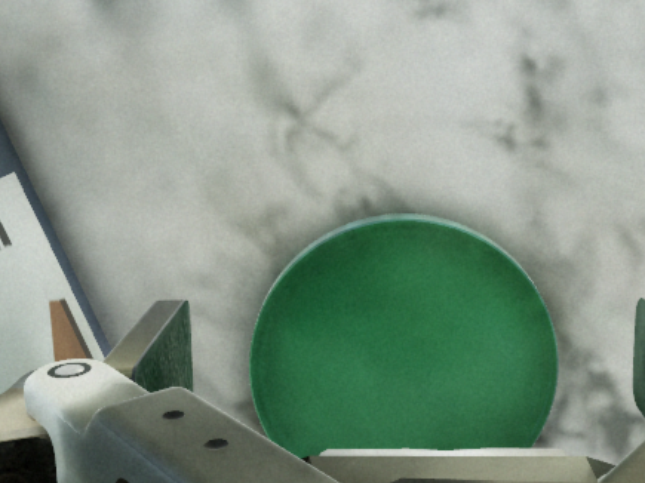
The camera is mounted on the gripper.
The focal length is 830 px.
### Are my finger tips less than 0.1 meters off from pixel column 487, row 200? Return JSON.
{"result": true}

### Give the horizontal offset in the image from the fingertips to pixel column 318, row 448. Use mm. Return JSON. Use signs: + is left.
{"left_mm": 24}

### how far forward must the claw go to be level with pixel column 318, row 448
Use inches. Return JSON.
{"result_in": 2.2}

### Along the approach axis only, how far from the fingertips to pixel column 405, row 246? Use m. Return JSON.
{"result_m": 0.056}

